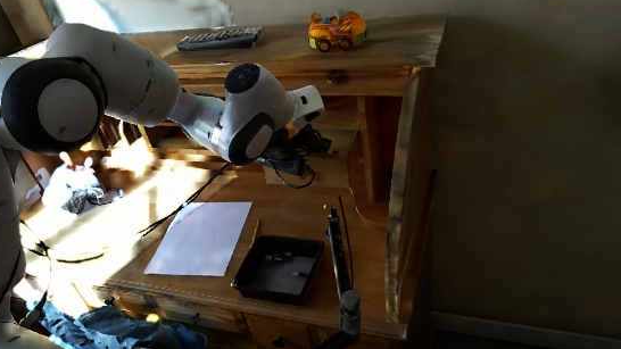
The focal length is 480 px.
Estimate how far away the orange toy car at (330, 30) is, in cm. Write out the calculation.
Real size ≈ 11.9 cm
Endpoints: (309, 32), (367, 28)
Size in pixels = sqrt((367 - 309)^2 + (32 - 28)^2) = 58 px
Distance from the camera = focal length * real size / size in pixels = 480 * 11.9 / 58 = 98.5 cm
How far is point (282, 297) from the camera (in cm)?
99.8
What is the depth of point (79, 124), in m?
0.52
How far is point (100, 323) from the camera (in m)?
1.10
